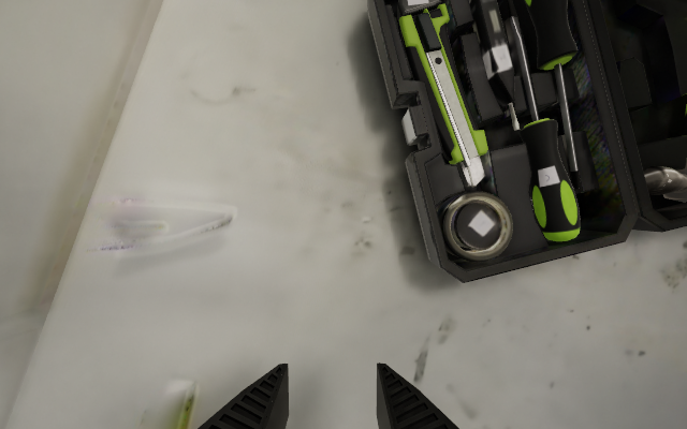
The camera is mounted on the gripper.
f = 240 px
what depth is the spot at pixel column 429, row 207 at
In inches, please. 7.0 inches, roughly.
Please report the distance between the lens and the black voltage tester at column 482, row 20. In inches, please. Roughly 7.3 inches from the viewpoint.
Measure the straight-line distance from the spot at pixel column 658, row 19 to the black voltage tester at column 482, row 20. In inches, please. Around 6.0 inches.
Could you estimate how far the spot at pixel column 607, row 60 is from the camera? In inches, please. 7.2 inches.
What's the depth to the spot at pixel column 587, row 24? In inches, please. The camera is 7.1 inches from the spot at pixel column 587, row 24.
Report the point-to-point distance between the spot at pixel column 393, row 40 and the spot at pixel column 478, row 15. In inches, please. My estimate is 2.8 inches.
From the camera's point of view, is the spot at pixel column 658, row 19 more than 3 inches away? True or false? True
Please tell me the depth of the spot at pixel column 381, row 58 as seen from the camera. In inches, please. Close to 7.8 inches.
